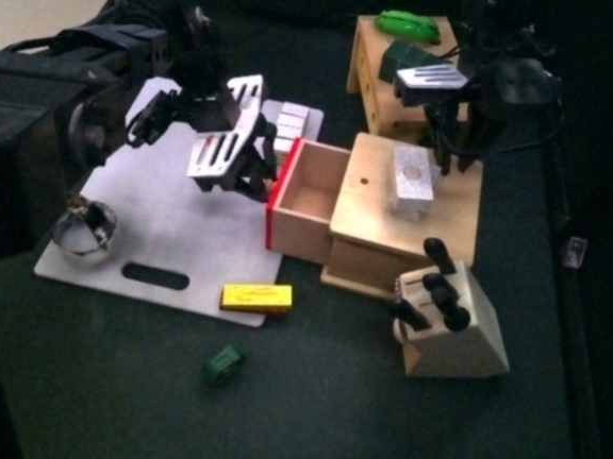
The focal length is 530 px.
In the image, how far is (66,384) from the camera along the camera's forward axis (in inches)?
21.53

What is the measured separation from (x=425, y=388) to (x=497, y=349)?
0.09 m

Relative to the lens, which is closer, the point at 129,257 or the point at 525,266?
the point at 129,257

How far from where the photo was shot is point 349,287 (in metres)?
0.62

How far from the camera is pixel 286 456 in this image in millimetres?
523

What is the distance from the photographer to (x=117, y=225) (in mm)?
619

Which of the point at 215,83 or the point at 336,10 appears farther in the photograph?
the point at 336,10

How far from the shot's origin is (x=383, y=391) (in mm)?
566

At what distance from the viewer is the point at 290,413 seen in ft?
1.79

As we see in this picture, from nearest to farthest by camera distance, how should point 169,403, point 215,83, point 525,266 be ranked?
point 215,83
point 169,403
point 525,266

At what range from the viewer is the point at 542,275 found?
0.66m

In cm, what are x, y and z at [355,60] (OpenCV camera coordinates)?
(7.2, -24.9, 78.0)

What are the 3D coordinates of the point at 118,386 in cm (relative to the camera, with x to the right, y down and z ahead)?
(-19.5, 16.3, 54.9)

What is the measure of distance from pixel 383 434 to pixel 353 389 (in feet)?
0.17

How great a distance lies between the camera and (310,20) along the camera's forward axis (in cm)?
89.9

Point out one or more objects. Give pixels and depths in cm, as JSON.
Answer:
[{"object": "yellow block", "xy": [281, 294], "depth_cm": 59.1}, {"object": "bright green oblong toy", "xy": [385, 27], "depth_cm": 69.8}, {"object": "white block", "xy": [406, 179], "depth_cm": 53.7}, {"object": "shiny metal container", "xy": [79, 211], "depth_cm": 57.4}]

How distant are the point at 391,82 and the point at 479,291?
0.28 metres

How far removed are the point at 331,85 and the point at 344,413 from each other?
509 millimetres
